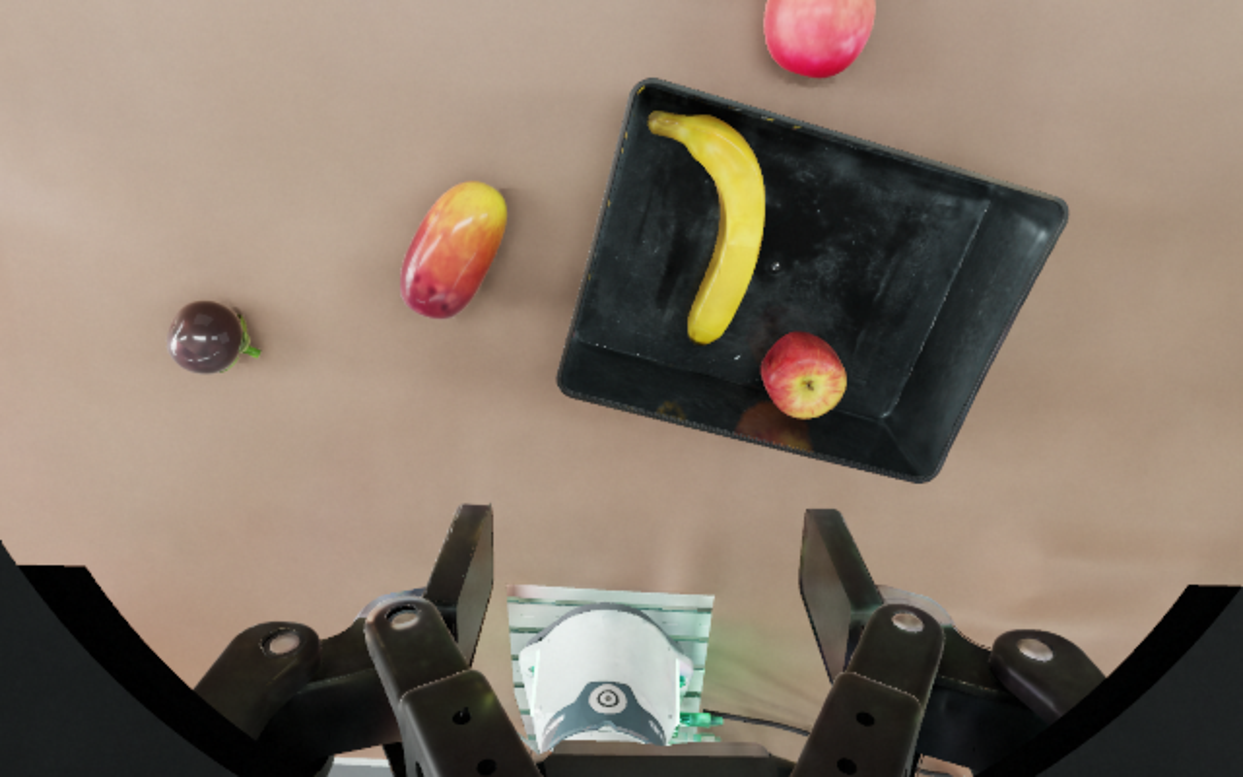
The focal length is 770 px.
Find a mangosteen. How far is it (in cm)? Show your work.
Location: (206, 337)
Endpoints: (192, 302), (223, 372)
Size in the image = √((223 − 192)² + (372 − 302)²) = 77 px
Physical size ≈ 6.2 cm
Depth = focal length × physical size ÷ size in the image = 770 × 6.2 ÷ 77 = 62.0 cm
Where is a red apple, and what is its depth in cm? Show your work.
Location: (793, 368)
Endpoints: (776, 340), (829, 409)
Size in the image = √((829 − 776)² + (409 − 340)²) = 87 px
Physical size ≈ 7.3 cm
Depth = focal length × physical size ÷ size in the image = 770 × 7.3 ÷ 87 = 64.6 cm
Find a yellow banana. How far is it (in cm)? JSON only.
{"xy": [731, 175], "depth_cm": 59.5}
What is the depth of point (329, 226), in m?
0.65
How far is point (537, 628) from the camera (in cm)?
84.7
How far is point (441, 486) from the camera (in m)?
0.76
